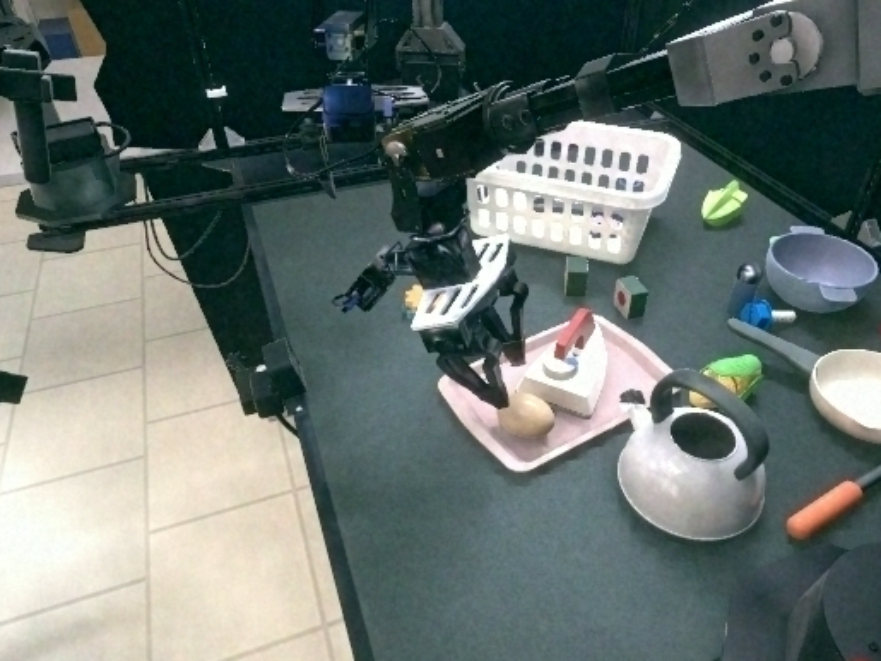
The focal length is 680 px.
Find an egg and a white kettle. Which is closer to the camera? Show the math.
Egg: pixel (520, 422), depth ≈ 62.2 cm
White kettle: pixel (702, 502), depth ≈ 53.7 cm
Depths: 53.7 < 62.2
Closer to the camera: white kettle
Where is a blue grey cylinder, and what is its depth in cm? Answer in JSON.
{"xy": [741, 293], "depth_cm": 77.5}
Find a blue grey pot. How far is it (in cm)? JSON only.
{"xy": [845, 276], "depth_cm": 83.3}
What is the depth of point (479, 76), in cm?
124.7
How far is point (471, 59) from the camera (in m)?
1.224
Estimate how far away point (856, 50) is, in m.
0.247
